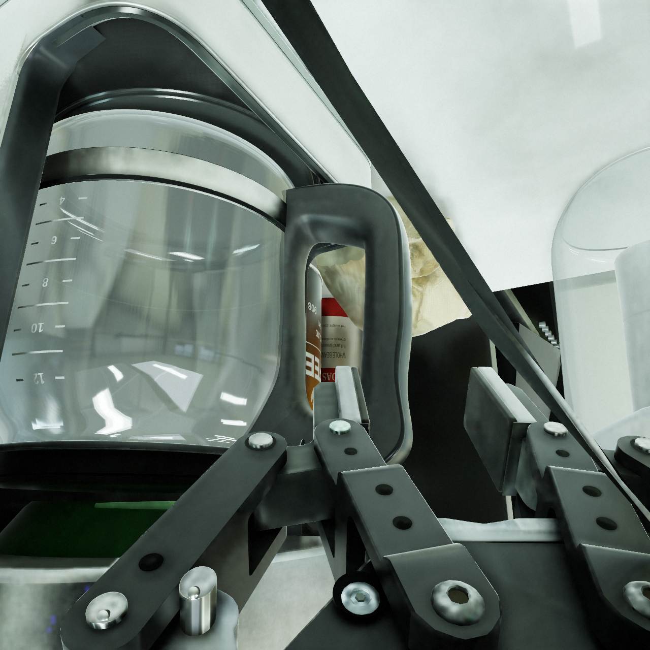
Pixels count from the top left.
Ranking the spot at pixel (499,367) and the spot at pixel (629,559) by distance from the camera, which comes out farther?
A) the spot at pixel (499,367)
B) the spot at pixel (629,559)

A

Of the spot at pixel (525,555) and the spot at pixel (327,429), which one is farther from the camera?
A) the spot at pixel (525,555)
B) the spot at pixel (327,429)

B

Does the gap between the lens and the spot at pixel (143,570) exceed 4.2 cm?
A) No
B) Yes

B

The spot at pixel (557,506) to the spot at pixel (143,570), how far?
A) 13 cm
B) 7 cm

B

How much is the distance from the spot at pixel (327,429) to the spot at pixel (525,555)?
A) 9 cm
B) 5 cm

B

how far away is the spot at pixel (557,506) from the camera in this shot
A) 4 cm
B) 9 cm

B

